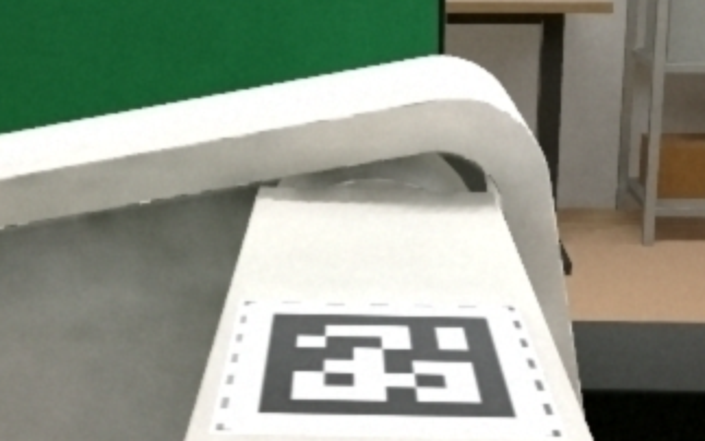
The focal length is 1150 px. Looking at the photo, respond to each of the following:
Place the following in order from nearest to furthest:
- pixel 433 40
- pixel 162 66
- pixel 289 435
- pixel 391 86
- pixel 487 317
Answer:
1. pixel 289 435
2. pixel 487 317
3. pixel 391 86
4. pixel 162 66
5. pixel 433 40

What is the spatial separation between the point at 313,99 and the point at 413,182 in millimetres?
20

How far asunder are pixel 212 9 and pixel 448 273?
788mm

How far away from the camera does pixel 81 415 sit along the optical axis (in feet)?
0.601

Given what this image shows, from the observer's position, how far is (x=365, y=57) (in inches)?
36.41

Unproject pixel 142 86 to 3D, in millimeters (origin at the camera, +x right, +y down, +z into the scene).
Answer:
(-157, -100, 856)

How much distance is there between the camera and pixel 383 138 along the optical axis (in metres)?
0.144

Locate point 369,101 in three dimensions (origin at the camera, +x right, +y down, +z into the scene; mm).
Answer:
(2, -15, 149)

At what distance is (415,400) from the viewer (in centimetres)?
9.0

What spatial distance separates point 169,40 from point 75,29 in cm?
6.9

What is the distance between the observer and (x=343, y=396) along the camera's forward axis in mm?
90

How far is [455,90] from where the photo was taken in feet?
0.481

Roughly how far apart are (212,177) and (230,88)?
0.738 metres

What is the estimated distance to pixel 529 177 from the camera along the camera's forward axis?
145mm

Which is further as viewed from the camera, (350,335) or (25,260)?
(25,260)

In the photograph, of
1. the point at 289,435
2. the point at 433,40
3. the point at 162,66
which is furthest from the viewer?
the point at 433,40

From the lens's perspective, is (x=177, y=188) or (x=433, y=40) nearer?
(x=177, y=188)

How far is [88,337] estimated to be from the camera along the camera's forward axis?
179 mm

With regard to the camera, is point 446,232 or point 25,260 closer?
point 446,232

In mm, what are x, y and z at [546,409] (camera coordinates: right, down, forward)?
(15, 15, 89)

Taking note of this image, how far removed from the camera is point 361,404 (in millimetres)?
89

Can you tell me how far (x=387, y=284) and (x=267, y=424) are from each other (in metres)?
0.031

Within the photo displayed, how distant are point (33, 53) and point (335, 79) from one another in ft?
2.323
